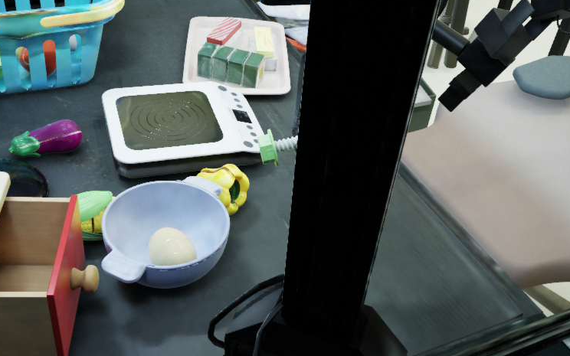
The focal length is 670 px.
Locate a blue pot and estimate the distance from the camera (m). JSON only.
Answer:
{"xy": [132, 205], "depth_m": 0.677}

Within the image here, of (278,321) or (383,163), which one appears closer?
(383,163)

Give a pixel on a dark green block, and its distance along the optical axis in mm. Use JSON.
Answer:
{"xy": [207, 52], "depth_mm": 927}

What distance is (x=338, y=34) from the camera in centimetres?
23.0

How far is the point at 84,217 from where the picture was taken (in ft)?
2.159

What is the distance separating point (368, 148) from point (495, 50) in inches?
22.18

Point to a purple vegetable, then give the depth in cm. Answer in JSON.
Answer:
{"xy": [31, 138], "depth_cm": 75.7}

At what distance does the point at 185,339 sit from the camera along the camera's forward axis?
600 millimetres

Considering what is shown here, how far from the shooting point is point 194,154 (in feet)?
2.483

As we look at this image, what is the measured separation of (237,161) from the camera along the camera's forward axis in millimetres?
784

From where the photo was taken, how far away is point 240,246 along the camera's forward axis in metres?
0.698

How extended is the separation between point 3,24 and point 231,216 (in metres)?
0.344

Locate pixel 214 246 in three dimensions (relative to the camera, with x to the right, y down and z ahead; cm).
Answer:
(-7.1, 6.8, 67.0)

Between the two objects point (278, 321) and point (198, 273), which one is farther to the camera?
point (198, 273)

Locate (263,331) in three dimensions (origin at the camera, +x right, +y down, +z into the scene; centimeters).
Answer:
(-1.1, 7.9, 34.3)

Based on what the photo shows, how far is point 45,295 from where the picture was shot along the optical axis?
500mm

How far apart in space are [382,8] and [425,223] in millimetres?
572

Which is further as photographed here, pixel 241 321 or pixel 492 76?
pixel 492 76

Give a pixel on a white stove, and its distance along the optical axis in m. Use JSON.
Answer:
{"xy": [216, 116], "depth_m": 0.820}

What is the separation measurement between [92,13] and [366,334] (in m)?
0.592

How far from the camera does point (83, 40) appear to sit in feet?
2.750
